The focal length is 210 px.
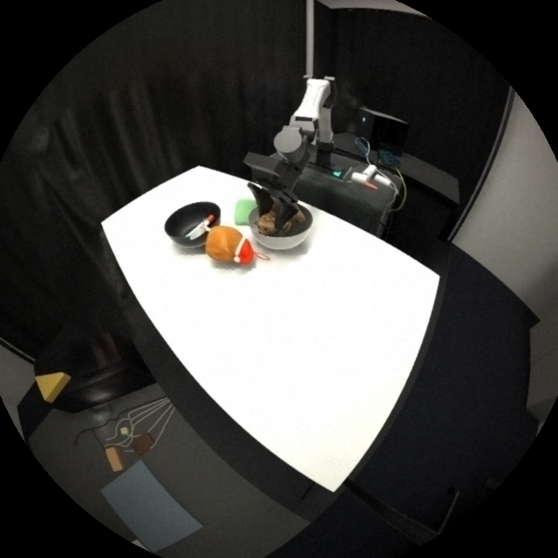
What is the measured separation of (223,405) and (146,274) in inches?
15.99

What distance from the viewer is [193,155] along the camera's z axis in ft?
3.55

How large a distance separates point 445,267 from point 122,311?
108.96 inches

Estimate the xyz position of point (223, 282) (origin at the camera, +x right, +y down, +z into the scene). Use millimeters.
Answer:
(-132, 7, 485)

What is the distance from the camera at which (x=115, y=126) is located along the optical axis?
0.61 meters

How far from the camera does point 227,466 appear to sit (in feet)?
2.33

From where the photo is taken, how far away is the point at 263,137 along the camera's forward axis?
1.40 metres

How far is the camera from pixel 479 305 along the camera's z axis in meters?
1.24

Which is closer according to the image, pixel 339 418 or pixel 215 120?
pixel 339 418

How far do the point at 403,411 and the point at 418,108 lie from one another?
2314 millimetres

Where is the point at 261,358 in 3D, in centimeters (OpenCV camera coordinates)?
(-3.2, 15.1, 37.3)

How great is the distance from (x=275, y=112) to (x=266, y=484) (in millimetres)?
2465

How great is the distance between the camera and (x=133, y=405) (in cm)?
85.4

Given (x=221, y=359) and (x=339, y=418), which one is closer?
(x=339, y=418)

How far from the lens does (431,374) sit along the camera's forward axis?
96.6 cm

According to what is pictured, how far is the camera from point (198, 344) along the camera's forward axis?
1.270ft

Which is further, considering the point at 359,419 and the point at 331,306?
the point at 331,306
